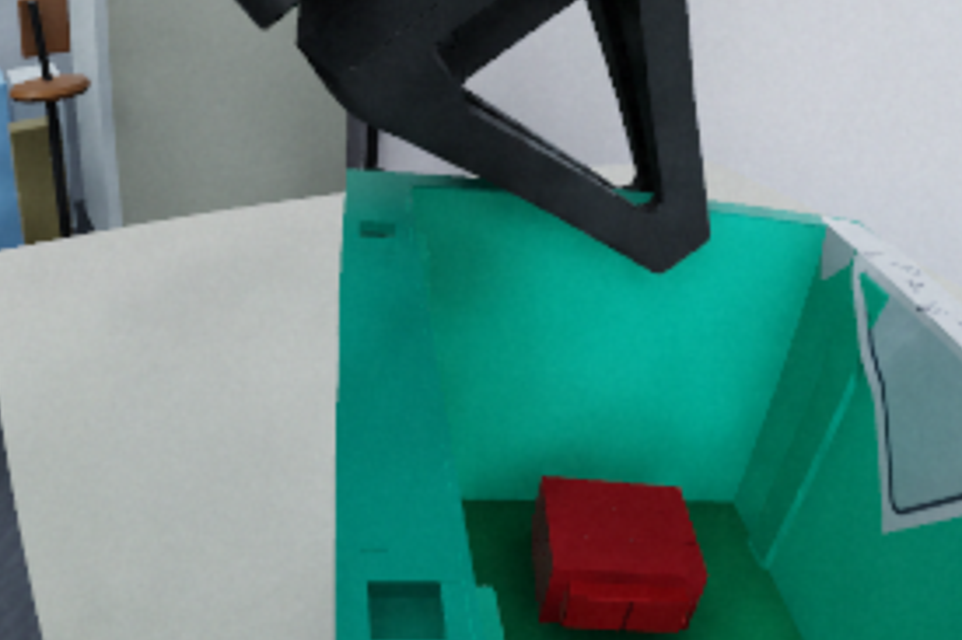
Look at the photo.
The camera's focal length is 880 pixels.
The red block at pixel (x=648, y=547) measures 0.036 m across.
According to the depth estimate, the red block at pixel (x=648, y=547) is 0.170 m from the camera.
